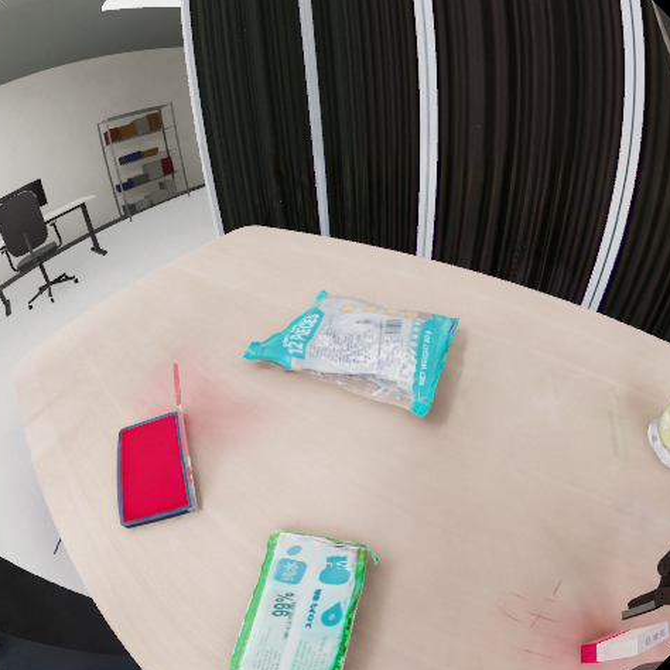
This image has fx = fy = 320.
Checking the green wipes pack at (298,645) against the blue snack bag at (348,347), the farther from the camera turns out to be the blue snack bag.
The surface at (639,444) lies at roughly twenty-four centimetres from the camera.
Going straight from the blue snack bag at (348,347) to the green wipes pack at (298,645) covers twenty-nine centimetres.
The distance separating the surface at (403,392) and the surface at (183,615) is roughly twenty-nine centimetres.
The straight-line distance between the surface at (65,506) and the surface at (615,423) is sixty-two centimetres.
